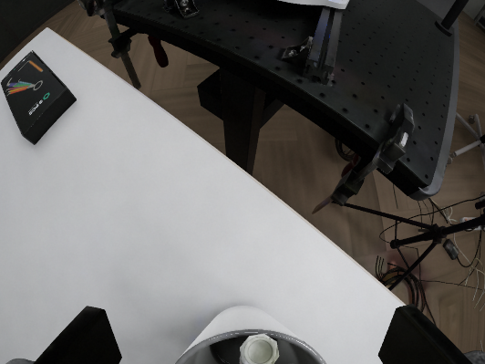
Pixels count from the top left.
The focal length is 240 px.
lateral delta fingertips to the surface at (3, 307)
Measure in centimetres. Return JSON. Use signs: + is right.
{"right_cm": -34}
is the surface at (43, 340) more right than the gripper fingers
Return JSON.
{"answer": false}
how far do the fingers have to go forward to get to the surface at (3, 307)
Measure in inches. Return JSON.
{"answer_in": 4}
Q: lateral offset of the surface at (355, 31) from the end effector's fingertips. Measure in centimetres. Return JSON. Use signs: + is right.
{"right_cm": 17}
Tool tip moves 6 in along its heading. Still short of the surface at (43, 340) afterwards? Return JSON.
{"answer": false}
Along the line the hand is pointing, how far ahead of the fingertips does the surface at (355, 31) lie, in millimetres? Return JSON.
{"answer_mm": 263}
